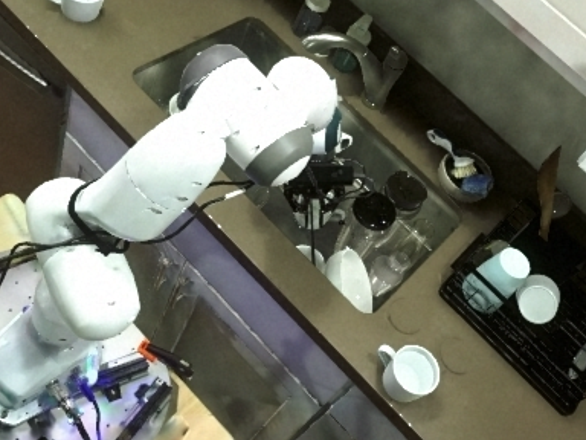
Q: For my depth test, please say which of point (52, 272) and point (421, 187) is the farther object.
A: point (421, 187)
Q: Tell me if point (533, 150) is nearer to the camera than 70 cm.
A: no
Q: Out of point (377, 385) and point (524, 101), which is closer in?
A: point (377, 385)
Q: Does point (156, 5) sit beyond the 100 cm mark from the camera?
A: yes
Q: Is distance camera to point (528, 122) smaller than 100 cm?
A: no
